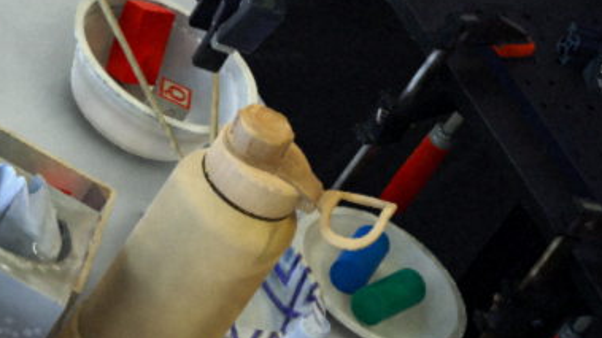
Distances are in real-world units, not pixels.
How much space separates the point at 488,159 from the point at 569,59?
165.6 centimetres

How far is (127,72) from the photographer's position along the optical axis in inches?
103.67

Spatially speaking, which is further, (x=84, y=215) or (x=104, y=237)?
(x=104, y=237)

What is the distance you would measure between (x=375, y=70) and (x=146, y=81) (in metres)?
1.737

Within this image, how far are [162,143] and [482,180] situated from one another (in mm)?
1759

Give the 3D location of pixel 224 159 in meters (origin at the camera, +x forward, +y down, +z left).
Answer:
(2.238, -0.006, 0.049)

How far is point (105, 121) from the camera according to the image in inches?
101.59

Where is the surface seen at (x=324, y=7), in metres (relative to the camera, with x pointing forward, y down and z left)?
(4.418, -0.204, -0.030)

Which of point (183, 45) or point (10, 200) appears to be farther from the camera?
point (183, 45)

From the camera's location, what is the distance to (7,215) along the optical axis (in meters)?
2.230

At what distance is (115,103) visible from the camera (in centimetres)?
256.3

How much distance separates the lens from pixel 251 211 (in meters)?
2.243

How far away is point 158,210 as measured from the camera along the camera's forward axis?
2274 mm

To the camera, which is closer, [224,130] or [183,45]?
[224,130]

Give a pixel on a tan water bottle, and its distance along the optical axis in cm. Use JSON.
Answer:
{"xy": [188, 278], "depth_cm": 226.5}

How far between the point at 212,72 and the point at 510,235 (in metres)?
0.297

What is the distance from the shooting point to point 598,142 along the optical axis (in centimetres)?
264.2

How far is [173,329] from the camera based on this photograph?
2.289 meters
